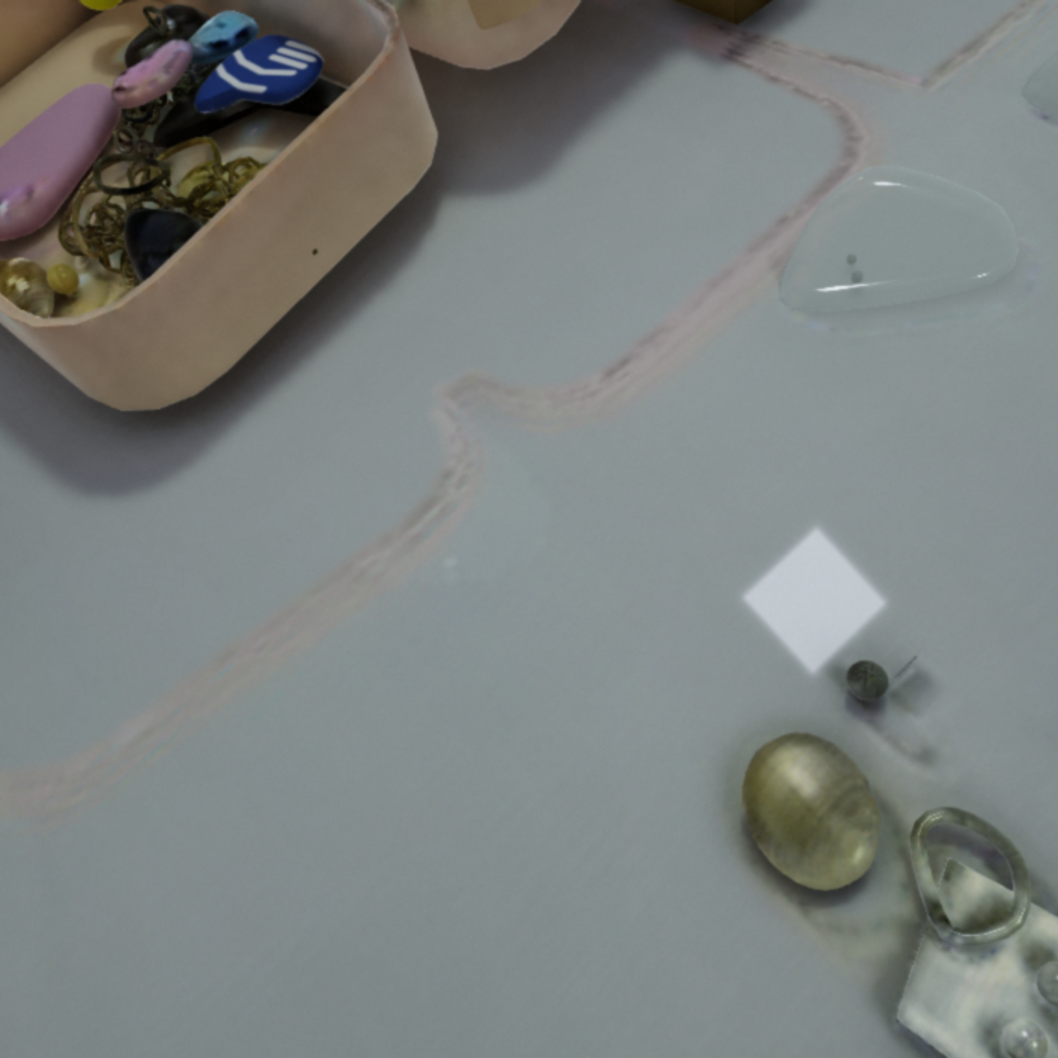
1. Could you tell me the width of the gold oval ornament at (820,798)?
0.7 inches
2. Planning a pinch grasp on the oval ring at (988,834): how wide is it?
0.6 inches
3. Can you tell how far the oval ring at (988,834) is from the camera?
4.9 inches
